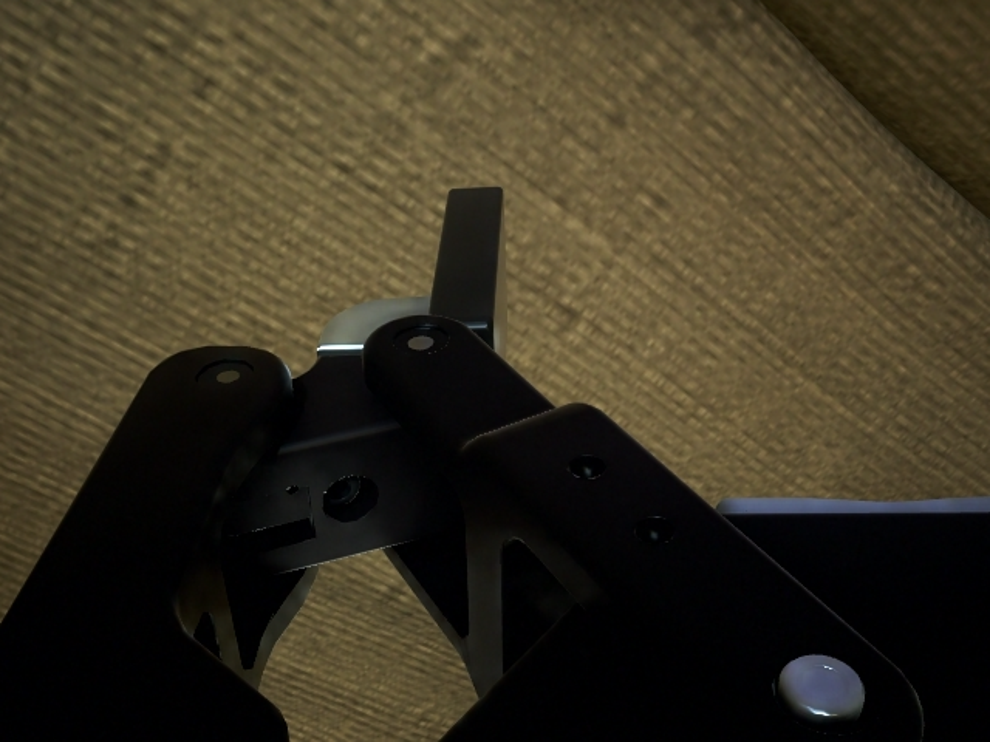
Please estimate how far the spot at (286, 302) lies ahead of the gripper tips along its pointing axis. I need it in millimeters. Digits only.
73
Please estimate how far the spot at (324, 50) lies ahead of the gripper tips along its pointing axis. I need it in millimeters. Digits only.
72
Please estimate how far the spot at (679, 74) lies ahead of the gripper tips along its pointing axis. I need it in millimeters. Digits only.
85
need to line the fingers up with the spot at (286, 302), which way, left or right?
left
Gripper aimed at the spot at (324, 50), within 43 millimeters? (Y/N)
N
